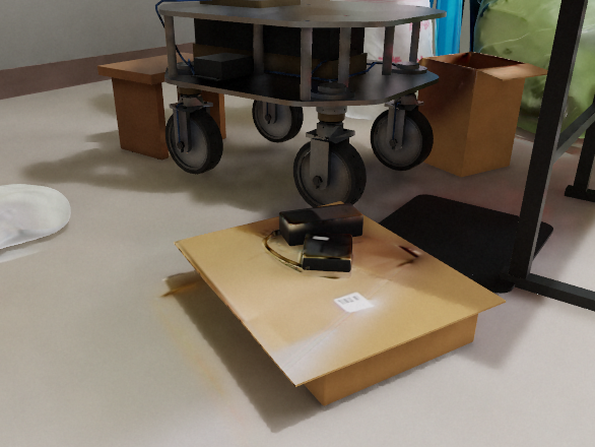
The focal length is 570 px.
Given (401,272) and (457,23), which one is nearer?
(401,272)

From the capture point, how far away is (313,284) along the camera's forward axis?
82.2 cm

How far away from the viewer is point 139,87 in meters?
1.535

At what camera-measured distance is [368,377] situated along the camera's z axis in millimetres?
738

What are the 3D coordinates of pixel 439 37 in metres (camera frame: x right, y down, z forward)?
(0.528, -0.694, 2.119)

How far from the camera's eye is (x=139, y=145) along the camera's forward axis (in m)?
1.621

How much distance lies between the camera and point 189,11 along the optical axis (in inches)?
46.00

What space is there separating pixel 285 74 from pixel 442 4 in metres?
1.077

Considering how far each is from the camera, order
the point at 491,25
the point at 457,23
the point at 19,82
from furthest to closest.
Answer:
the point at 19,82, the point at 457,23, the point at 491,25

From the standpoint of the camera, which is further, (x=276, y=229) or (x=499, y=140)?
(x=499, y=140)

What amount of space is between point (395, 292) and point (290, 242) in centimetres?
20.4

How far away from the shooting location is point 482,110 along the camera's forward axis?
1428 millimetres

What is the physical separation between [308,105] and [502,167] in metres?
0.723

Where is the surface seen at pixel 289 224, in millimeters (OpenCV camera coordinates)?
(-12, 1, 918)

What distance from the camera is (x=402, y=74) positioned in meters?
1.341

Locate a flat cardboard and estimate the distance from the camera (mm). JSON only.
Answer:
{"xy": [318, 322], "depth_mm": 737}

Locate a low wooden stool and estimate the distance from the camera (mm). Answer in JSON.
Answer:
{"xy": [142, 75], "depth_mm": 1470}

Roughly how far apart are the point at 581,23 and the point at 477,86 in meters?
0.589

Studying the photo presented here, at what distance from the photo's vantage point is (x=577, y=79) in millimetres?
1682
